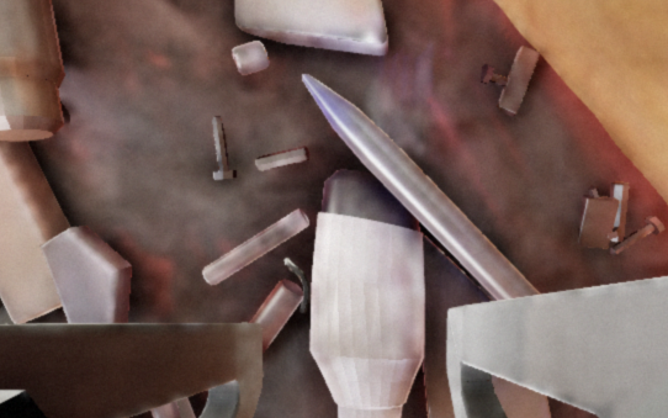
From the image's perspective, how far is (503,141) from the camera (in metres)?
0.115

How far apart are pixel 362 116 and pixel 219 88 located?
3.9cm

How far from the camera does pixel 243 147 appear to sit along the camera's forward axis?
11.3cm

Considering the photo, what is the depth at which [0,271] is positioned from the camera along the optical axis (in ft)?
0.337

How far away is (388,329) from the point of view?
92 millimetres

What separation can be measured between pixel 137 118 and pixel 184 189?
20mm

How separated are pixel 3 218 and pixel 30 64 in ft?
0.134

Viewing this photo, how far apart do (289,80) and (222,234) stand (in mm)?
46

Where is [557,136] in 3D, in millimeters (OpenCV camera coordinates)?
(67, -22, 115)

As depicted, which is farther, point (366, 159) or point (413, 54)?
point (413, 54)

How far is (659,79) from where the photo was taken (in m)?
0.084

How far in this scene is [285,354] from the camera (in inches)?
4.55

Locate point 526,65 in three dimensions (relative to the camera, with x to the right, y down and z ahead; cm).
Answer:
(5.8, -4.3, 11.5)

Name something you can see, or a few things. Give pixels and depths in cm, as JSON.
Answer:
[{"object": "flat rectangular block", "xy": [24, 206], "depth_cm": 10.1}, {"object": "pen", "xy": [486, 271], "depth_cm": 9.7}, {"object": "light grey tapered nozzle", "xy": [370, 236], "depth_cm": 9.8}]

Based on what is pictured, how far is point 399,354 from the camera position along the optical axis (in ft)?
0.299

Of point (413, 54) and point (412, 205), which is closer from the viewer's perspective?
point (412, 205)

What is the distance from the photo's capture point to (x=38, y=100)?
8.1cm
